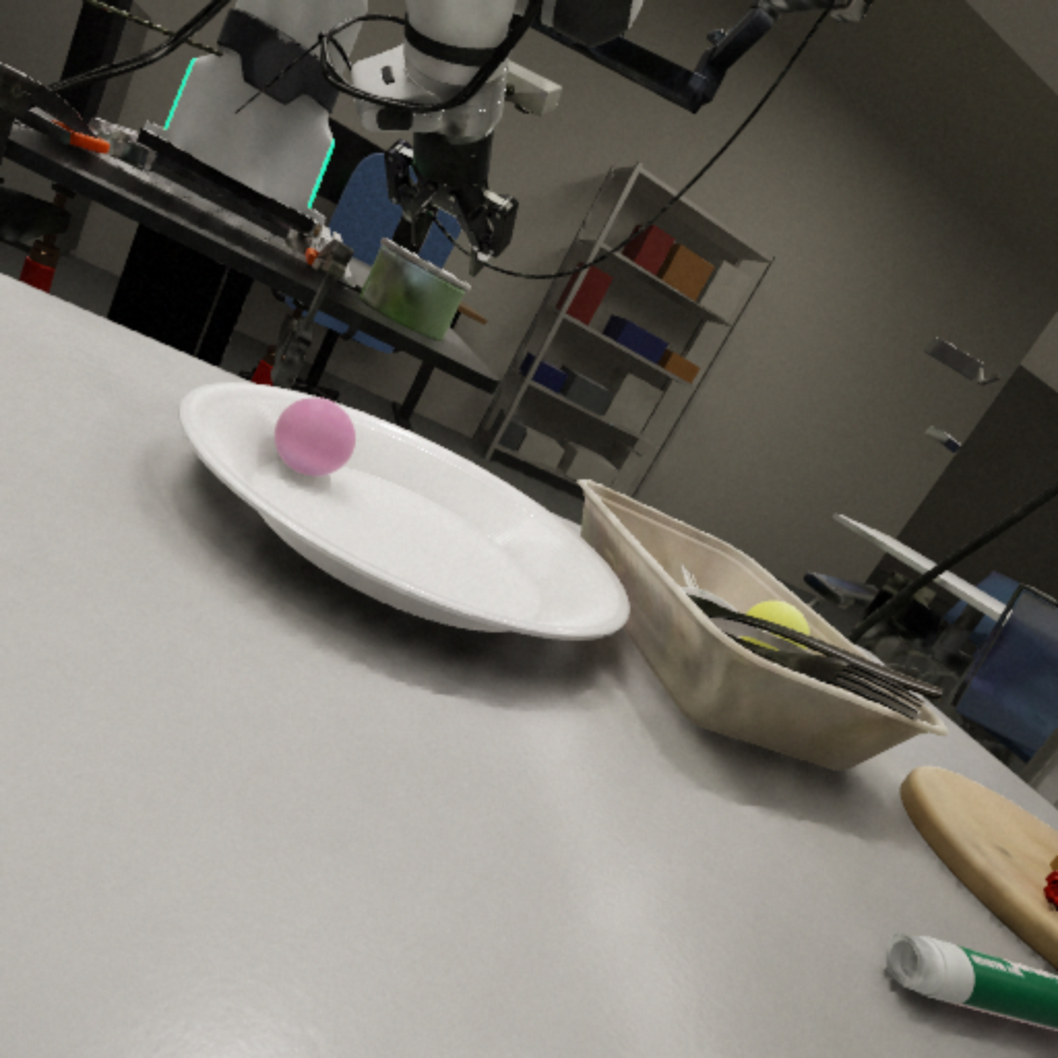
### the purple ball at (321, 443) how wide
1.5 inches.

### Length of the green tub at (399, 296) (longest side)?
3.8 inches.

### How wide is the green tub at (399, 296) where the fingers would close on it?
2.3 inches.

